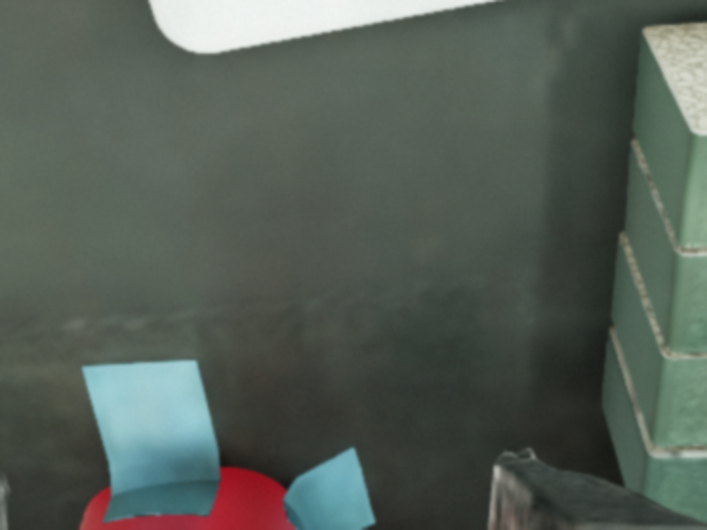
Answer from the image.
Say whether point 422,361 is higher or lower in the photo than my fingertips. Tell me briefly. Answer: Point 422,361 is higher in the photo.
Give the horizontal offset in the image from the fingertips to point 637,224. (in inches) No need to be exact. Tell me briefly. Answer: Maybe 3 inches to the right.
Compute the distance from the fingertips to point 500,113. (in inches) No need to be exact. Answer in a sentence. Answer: I estimate 4 inches.
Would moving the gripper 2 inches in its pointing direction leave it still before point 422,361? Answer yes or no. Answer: yes
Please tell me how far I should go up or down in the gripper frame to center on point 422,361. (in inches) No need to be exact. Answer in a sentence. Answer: Move 2 inches down.
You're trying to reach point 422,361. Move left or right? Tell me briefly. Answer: Right, I think.
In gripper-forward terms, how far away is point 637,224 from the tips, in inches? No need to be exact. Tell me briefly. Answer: Roughly 3 inches.
